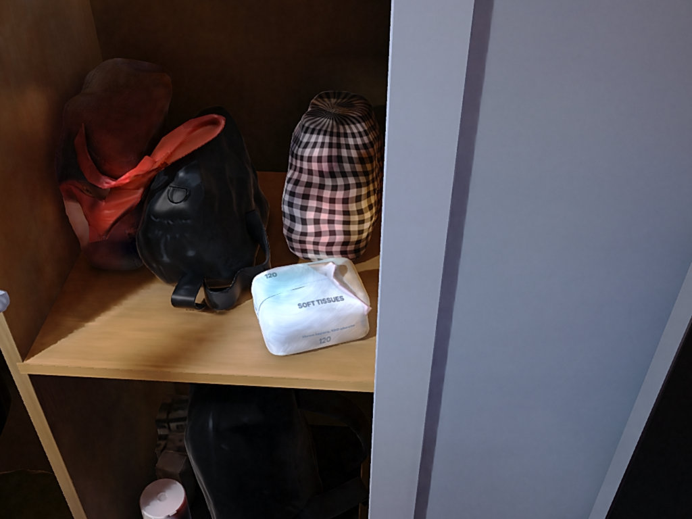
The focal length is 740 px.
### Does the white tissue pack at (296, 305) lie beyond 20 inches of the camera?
Yes.

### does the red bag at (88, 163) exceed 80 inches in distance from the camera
No.

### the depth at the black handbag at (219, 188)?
About 39.5 inches.

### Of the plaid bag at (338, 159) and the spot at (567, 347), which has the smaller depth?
The spot at (567, 347).

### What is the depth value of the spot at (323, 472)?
About 59.6 inches.

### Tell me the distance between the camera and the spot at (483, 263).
About 26.6 inches.

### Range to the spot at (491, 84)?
About 22.1 inches.

